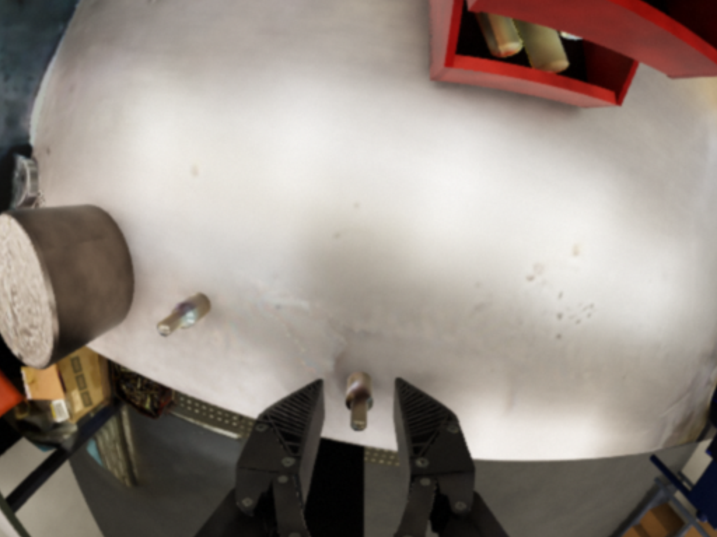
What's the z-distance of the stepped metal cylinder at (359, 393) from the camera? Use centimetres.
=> 16.6 centimetres
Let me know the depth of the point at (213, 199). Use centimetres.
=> 17.0 centimetres
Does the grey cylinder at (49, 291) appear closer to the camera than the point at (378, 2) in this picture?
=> yes
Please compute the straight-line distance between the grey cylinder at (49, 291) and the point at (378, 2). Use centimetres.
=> 23.1 centimetres
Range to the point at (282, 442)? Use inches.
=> 4.7 inches
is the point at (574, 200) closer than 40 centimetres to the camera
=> yes
